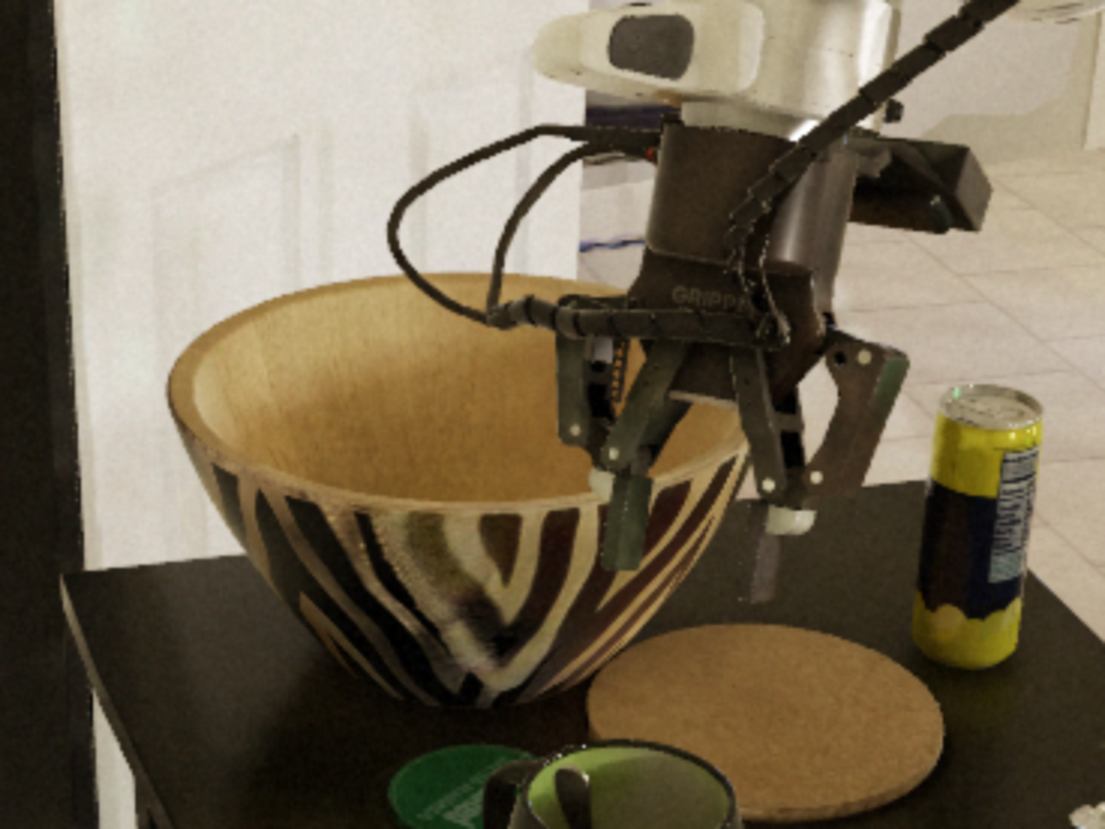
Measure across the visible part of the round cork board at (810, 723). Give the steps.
Actual size ≈ 18.2 cm
Edges: (586, 723), (942, 723)
Size in pixels = 942 − 586 = 356 px
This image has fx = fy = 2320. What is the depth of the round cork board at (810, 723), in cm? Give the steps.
Distance = focal length × actual size / size in pixels = 2320 × 18.2 / 356 = 118.6 cm
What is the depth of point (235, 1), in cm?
176.4
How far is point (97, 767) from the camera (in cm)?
186.5
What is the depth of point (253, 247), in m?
1.869
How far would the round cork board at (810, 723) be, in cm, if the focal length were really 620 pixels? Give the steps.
Distance = focal length × actual size / size in pixels = 620 × 18.2 / 356 = 31.7 cm
